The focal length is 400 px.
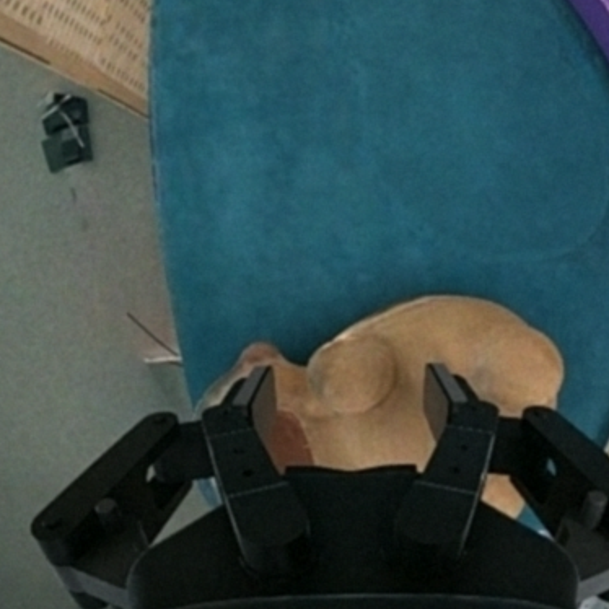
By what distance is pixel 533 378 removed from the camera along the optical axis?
0.142 metres

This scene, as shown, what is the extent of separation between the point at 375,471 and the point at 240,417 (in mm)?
43

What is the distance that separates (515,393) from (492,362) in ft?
0.055

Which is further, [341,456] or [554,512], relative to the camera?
[341,456]

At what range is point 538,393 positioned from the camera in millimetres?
142

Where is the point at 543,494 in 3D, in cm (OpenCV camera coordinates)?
(6.6, 5.3, 8.7)

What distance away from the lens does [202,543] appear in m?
0.063

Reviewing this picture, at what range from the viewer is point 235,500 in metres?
0.064

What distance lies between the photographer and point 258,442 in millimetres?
87

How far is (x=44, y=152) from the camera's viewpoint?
3.188 feet

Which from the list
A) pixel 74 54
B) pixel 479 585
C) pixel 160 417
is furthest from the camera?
pixel 74 54

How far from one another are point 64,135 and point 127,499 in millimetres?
1233

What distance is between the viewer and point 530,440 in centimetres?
9.3

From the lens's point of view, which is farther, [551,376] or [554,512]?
[551,376]

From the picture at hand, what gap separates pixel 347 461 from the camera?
0.184 m

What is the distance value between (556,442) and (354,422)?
0.110 m

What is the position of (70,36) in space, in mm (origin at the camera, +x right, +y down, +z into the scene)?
(-339, -379, 405)

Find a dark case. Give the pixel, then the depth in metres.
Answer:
(65,145), 0.962 metres
